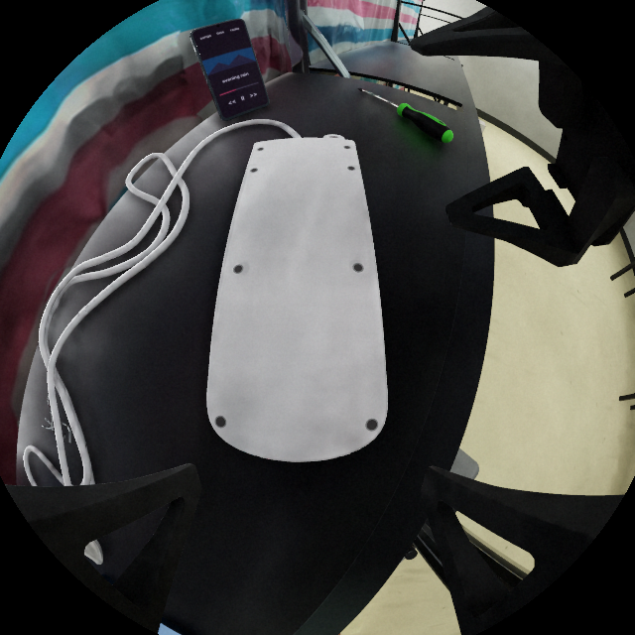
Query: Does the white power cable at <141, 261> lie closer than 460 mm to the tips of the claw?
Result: Yes.
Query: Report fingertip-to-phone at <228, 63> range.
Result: About 421 mm.
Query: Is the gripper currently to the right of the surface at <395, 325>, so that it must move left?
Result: No.
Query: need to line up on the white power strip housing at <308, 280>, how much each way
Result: Left by 2 mm / up by 80 mm.
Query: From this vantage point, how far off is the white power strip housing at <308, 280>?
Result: About 133 mm.
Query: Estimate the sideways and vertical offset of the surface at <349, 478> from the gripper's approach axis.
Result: Right by 22 mm / down by 35 mm.
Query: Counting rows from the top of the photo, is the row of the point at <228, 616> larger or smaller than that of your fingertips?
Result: Larger.
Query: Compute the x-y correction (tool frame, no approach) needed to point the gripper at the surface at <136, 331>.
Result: Left by 135 mm / up by 48 mm.
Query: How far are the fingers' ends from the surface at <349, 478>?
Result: About 61 mm.
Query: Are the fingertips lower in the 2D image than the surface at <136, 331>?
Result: Yes.
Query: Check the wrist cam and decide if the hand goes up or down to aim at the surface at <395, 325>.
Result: Up.
